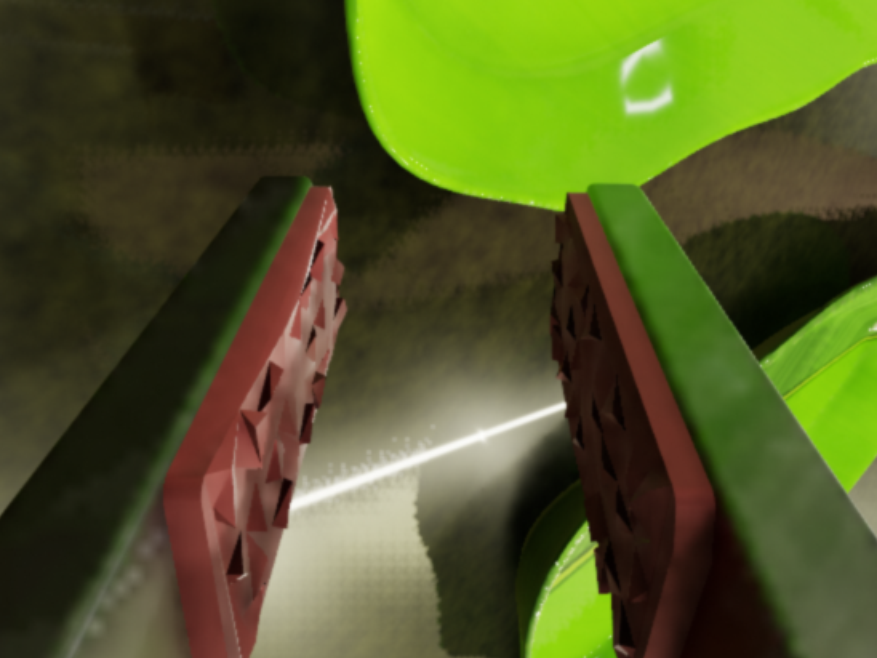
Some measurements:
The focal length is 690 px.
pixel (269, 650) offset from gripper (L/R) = left by 4 cm
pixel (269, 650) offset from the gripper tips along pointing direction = 3 cm
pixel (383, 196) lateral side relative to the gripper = left
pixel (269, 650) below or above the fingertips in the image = below
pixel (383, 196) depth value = 12 cm
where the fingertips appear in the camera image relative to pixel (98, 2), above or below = below
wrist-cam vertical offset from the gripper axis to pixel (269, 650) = down by 11 cm
